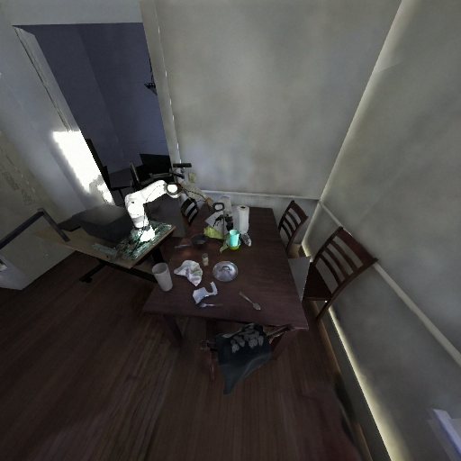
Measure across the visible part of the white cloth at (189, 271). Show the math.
True span: about 13.6 cm
Edge pixels: (186, 277), (195, 262)
Span in pixels = sqrt((195 - 186)^2 + (277 - 262)^2) = 17 px
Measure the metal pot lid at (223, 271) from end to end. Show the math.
True span: about 19.4 cm
Edge pixels: (212, 271), (237, 271)
Span in pixels = 237 - 212 = 25 px
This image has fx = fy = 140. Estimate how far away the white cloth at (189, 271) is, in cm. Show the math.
Depth = focal length * true span / span in pixels = 140 * 13.6 / 17 = 112.0 cm
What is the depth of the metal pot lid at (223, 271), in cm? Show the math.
Depth = focal length * true span / span in pixels = 140 * 19.4 / 25 = 108.6 cm
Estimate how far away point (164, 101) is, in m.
1.463
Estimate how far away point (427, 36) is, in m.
0.840
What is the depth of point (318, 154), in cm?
160.3
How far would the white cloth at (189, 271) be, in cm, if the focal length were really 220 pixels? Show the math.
Depth = focal length * true span / span in pixels = 220 * 13.6 / 17 = 176.0 cm
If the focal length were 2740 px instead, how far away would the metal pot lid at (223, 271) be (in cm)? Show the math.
Depth = focal length * true span / span in pixels = 2740 * 19.4 / 25 = 2126.2 cm
